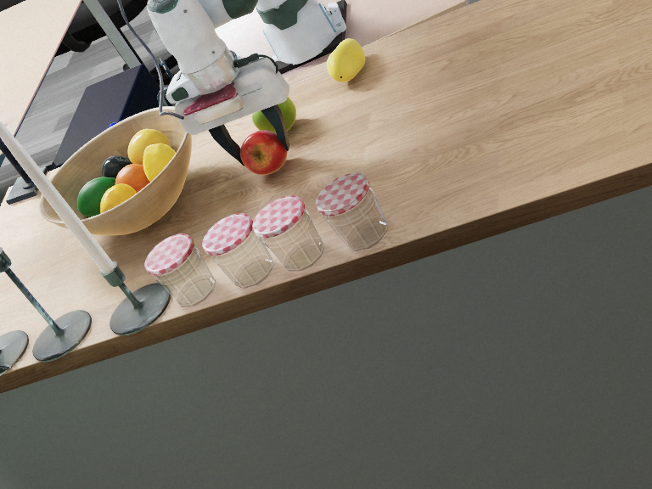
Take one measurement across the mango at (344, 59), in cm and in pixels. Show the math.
Physical size ≈ 6.1 cm
Opposite edges: (334, 49), (357, 72)
Size in pixels = sqrt((357 - 334)^2 + (72 - 49)^2) = 33 px
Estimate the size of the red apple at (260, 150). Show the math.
Physical size ≈ 7.8 cm
Opposite edges: (250, 134), (274, 172)
Size in pixels = sqrt((274 - 250)^2 + (172 - 134)^2) = 45 px
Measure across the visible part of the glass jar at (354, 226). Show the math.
Physical size ≈ 7.7 cm
Opposite edges: (339, 236), (382, 210)
Size in pixels = sqrt((382 - 339)^2 + (236 - 210)^2) = 50 px
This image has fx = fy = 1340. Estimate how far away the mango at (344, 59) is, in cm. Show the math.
Depth = focal length * physical size / size in pixels = 1340 * 6.1 / 33 = 247.7 cm
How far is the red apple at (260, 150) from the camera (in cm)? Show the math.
Depth = focal length * physical size / size in pixels = 1340 * 7.8 / 45 = 232.3 cm
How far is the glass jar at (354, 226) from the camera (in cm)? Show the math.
Depth = focal length * physical size / size in pixels = 1340 * 7.7 / 50 = 206.4 cm
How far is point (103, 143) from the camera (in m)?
2.563
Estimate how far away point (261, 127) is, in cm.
242.8
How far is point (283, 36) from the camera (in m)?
2.940
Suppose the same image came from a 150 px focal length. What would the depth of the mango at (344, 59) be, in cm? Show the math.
Depth = focal length * physical size / size in pixels = 150 * 6.1 / 33 = 27.7 cm
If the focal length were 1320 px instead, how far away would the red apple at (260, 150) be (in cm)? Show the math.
Depth = focal length * physical size / size in pixels = 1320 * 7.8 / 45 = 228.8 cm
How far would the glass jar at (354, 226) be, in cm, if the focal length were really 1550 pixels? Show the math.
Depth = focal length * physical size / size in pixels = 1550 * 7.7 / 50 = 238.7 cm
